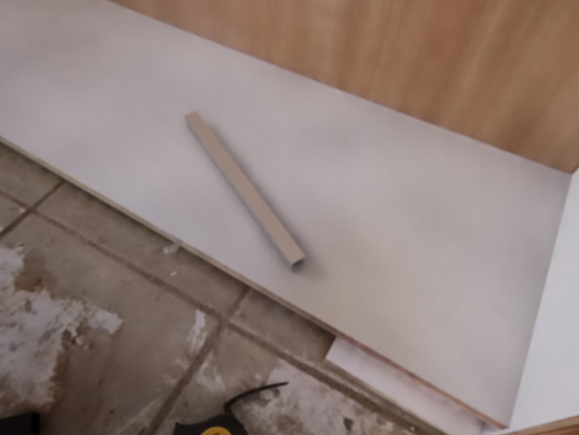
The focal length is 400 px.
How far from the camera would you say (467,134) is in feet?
1.693

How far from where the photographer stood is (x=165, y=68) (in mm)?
577

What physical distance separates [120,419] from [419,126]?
0.485m

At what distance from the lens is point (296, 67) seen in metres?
0.572

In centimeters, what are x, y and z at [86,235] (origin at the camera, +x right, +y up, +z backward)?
(-25.4, -2.3, -50.2)

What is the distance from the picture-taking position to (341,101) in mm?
550

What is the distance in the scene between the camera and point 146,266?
18.89 inches

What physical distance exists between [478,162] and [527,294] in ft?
0.580

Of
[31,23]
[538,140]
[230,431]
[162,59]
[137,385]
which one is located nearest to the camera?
[230,431]

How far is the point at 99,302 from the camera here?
453mm

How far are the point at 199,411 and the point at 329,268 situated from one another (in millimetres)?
192

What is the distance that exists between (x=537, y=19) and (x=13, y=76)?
0.640 meters

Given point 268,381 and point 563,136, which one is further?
point 563,136

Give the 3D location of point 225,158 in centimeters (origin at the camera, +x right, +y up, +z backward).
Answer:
(-7.4, 6.7, -45.9)

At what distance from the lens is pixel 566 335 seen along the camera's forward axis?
308mm

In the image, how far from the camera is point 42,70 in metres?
0.564

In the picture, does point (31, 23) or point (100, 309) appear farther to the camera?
point (31, 23)

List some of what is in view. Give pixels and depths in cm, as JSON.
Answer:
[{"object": "black bar", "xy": [10, 424], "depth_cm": 36.5}]
